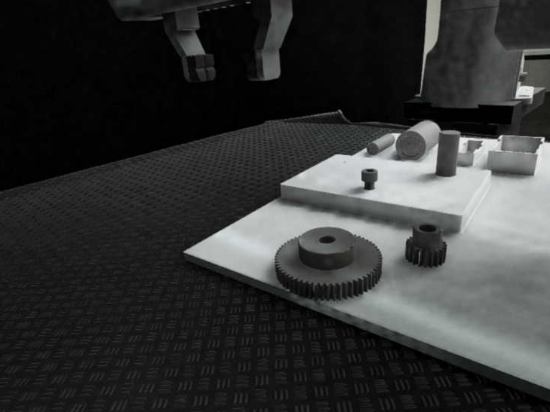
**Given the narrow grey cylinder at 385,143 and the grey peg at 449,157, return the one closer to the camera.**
Should be the grey peg.

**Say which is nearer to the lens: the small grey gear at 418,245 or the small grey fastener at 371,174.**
Looks like the small grey gear.

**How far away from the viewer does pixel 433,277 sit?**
20.9 centimeters or so.

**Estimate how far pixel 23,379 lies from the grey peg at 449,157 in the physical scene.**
That's roughly 31.8 centimeters.

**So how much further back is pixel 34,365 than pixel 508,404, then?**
3.7 centimeters behind.

